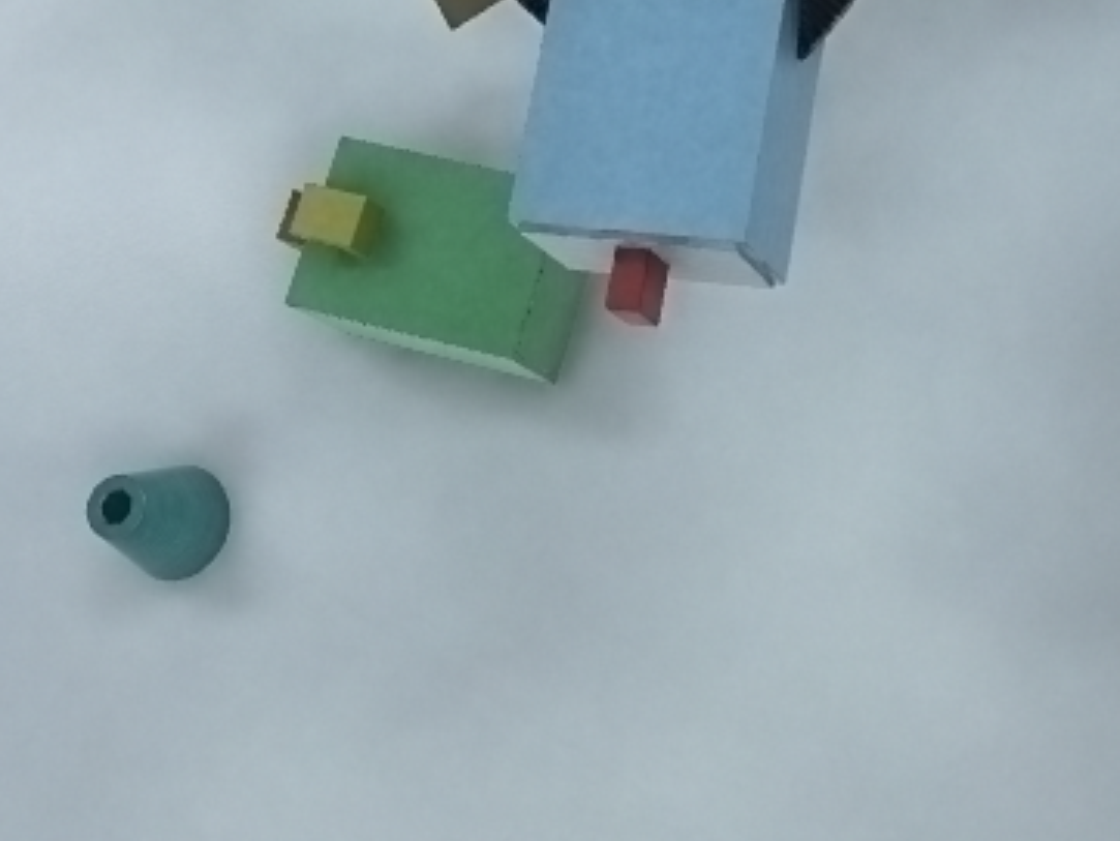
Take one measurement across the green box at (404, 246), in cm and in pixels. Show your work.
Real size: about 12.5 cm
Edge pixels: (285, 217), (583, 291)
Size in the image = sqrt((583 - 285)^2 + (291 - 217)^2) = 307 px
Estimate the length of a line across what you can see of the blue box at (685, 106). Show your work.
Real size: about 9.2 cm
Edge pixels: (534, 81), (809, 127)
Size in the image = sqrt((809 - 534)^2 + (127 - 81)^2) = 279 px
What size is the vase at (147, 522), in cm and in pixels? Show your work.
Real size: about 5.9 cm
Edge pixels: (90, 522), (228, 522)
Size in the image = 228 - 90 = 138 px
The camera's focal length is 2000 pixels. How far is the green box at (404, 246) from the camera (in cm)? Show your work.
Distance = focal length * real size / size in the image = 2000 * 12.5 / 307 = 81.4 cm
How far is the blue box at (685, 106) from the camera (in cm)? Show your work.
Distance = focal length * real size / size in the image = 2000 * 9.2 / 279 = 65.9 cm
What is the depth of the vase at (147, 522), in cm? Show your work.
Distance = focal length * real size / size in the image = 2000 * 5.9 / 138 = 85.5 cm
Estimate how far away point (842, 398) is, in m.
0.813
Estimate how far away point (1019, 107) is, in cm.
83.3
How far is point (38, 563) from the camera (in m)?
0.871
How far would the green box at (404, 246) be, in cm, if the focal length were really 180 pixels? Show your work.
Distance = focal length * real size / size in the image = 180 * 12.5 / 307 = 7.3 cm
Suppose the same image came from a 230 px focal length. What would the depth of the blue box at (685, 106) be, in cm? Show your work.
Distance = focal length * real size / size in the image = 230 * 9.2 / 279 = 7.6 cm
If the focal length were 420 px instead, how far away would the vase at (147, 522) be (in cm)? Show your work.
Distance = focal length * real size / size in the image = 420 * 5.9 / 138 = 18.0 cm
